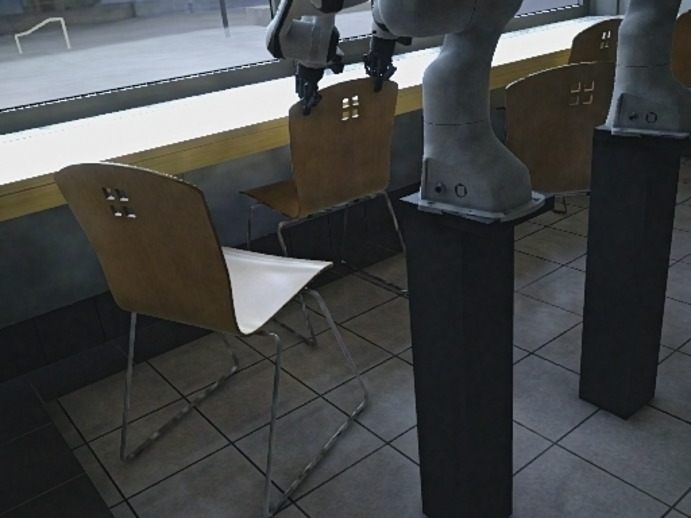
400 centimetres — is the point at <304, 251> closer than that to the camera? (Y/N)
Y
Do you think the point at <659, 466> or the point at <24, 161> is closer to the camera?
the point at <659, 466>
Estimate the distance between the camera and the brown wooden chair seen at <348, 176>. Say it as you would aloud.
two hundred thirteen centimetres
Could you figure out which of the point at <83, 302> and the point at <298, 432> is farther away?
the point at <83, 302>
